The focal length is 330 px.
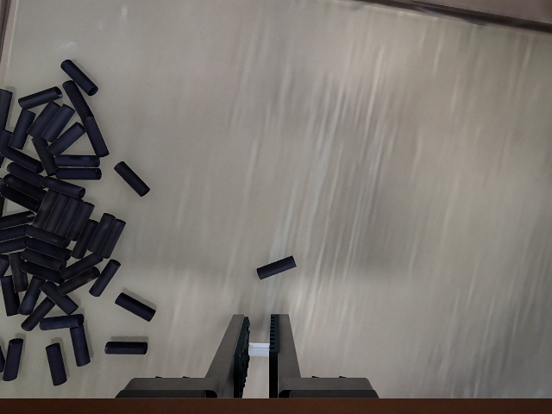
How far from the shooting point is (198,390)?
0.288ft

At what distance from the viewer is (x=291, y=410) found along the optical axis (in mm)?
75

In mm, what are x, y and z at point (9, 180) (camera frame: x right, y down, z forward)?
(-138, -14, 169)

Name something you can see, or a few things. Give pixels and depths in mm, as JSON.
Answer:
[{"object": "loose black sleeve", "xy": [139, 184], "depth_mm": 170}]

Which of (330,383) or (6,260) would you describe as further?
(6,260)

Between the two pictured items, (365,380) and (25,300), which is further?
(25,300)

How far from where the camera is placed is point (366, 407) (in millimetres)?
76

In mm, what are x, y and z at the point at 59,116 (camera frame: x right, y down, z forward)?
(-111, -47, 168)

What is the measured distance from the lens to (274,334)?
14.0 centimetres

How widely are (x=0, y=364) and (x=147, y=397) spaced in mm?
148

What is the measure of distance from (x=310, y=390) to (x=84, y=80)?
17.6 cm

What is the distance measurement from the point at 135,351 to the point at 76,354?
0.031 meters

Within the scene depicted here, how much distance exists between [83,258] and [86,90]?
0.087 meters

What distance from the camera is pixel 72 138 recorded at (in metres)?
0.169

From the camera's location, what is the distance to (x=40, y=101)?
0.556 ft

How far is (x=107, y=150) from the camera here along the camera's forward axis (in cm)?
17.1

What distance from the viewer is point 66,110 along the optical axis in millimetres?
168

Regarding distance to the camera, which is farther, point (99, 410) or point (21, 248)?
point (21, 248)
